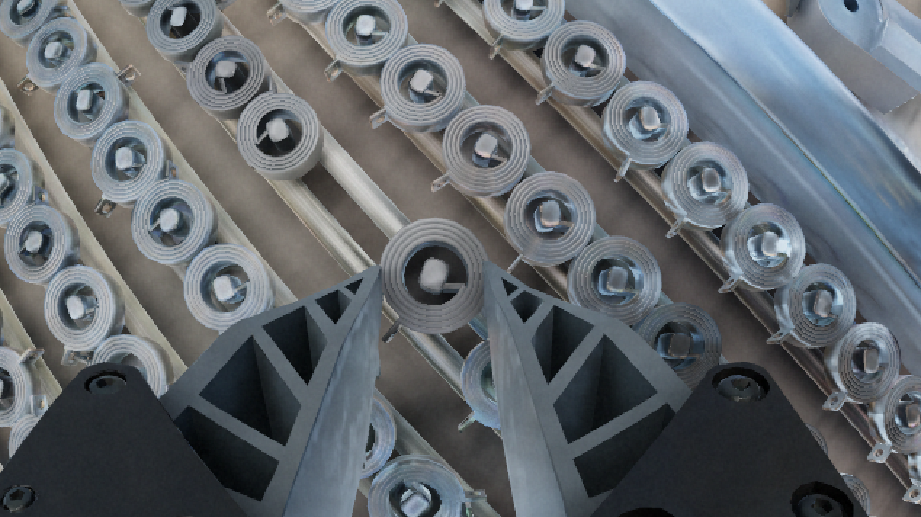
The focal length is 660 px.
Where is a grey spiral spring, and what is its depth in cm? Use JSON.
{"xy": [432, 278], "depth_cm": 11.7}
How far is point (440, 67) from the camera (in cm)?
16.1
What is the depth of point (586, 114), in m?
0.165
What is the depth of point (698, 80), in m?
0.163
